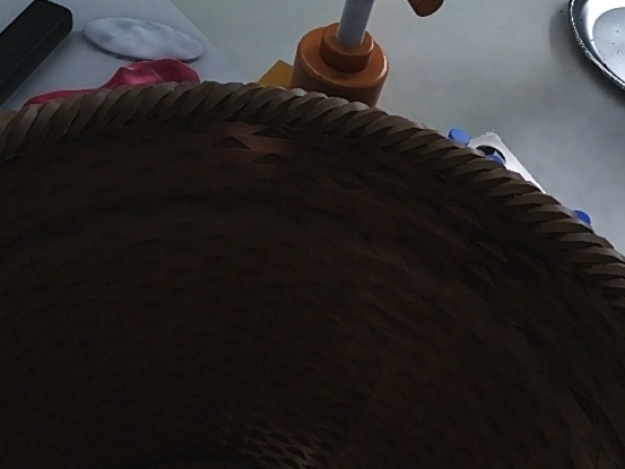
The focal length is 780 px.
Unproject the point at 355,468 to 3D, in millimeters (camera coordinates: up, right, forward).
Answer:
(-115, 21, 382)

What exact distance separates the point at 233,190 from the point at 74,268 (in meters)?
0.06

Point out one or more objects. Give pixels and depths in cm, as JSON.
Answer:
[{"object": "long black bar", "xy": [19, 62], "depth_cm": 53.9}]

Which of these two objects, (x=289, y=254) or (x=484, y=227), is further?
(x=289, y=254)

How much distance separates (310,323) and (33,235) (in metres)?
0.12

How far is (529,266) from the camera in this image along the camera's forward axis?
0.863ft

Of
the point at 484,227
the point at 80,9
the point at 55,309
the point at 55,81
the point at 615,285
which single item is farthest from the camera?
the point at 80,9

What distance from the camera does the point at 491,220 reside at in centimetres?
26.5

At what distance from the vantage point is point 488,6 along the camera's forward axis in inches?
29.24

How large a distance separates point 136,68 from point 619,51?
45.8cm

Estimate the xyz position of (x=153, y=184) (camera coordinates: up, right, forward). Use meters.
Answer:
(0.017, -0.056, 0.272)

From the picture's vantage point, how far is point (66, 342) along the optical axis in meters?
0.31

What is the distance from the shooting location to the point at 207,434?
1.322 ft

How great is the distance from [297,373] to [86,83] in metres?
0.32

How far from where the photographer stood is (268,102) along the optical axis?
25.2 centimetres

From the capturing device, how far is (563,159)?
0.64 m

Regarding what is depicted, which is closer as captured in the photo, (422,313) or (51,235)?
(51,235)

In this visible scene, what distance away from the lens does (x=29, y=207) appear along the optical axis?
9.88 inches
